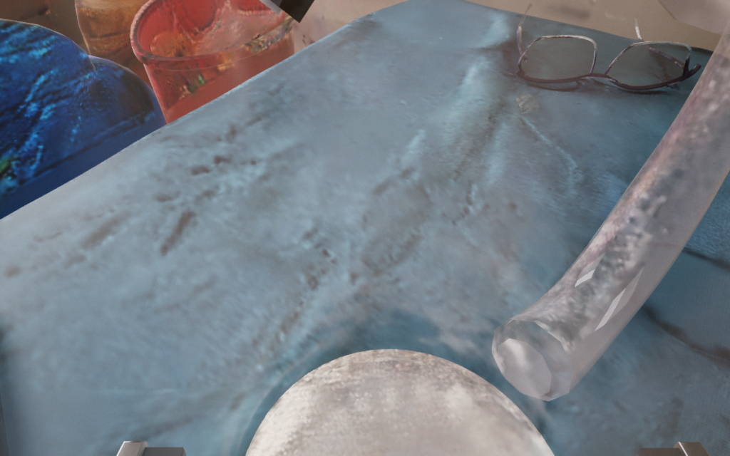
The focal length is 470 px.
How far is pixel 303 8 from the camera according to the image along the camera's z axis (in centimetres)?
6.8

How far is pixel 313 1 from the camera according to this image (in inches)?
2.69

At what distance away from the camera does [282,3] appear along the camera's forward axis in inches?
2.63

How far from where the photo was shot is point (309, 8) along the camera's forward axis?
0.069 meters

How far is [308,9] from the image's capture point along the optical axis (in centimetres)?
6.9

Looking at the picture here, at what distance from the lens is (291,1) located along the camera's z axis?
0.219 feet

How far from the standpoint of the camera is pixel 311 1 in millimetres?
68

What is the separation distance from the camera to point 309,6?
0.068 m

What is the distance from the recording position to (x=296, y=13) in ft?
0.224
